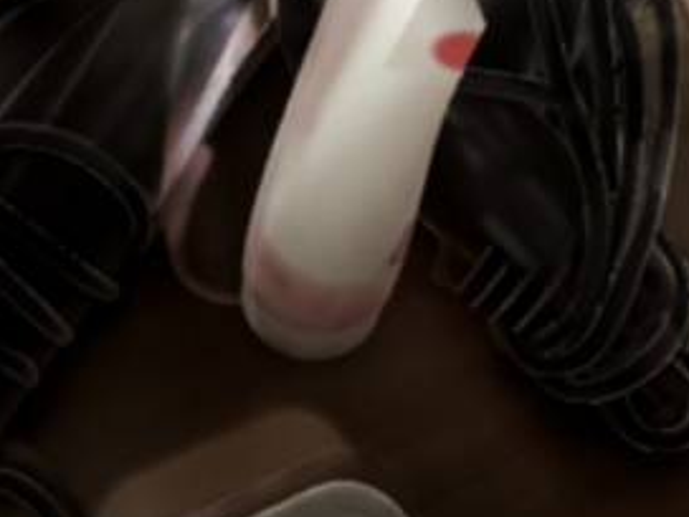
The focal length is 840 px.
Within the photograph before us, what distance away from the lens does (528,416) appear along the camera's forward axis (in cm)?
31.4

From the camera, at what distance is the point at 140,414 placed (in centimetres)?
29.2

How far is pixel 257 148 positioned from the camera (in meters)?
0.357

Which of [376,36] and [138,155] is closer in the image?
[376,36]

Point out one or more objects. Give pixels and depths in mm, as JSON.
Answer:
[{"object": "black hair straightener", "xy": [193, 34], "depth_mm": 327}]

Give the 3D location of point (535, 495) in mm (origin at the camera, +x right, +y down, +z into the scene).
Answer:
(64, 81, 300)

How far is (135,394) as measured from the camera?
29.5cm

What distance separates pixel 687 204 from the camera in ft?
1.219

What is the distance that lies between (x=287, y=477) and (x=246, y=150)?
140 mm

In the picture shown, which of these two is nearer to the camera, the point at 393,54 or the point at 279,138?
the point at 393,54

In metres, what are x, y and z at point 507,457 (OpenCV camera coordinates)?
(0.055, 0.070, 0.306)

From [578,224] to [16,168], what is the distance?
18.9cm

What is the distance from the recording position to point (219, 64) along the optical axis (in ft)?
1.075

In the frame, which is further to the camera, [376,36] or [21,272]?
[21,272]

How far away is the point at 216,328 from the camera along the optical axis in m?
0.313

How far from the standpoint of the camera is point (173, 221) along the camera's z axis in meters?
0.334

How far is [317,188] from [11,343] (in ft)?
0.377

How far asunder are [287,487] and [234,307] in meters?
0.072
